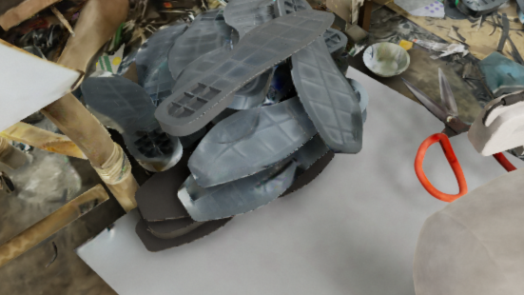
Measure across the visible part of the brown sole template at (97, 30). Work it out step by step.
Physical span ≈ 7.1 cm
Opposite edges: (79, 16), (108, 39)
Span in pixels = √((108 - 79)² + (39 - 16)²) = 37 px
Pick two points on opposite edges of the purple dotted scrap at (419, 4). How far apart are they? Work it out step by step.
Physical span ≈ 9.7 cm
Opposite edges: (393, 2), (442, 6)
Span in pixels = √((442 - 393)² + (6 - 2)²) = 49 px
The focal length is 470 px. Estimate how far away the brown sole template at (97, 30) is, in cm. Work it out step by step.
Distance = focal length × physical span / span in pixels = 470 × 7.1 / 37 = 90.2 cm
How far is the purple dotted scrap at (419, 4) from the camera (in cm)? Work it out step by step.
Distance = focal length × physical span / span in pixels = 470 × 9.7 / 49 = 93.0 cm
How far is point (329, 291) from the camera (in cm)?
59.5
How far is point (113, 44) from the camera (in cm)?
95.3
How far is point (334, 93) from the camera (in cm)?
60.9
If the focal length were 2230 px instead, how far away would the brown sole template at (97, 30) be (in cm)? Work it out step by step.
Distance = focal length × physical span / span in pixels = 2230 × 7.1 / 37 = 427.9 cm
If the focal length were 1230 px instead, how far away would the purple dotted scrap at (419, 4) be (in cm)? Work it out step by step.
Distance = focal length × physical span / span in pixels = 1230 × 9.7 / 49 = 243.5 cm
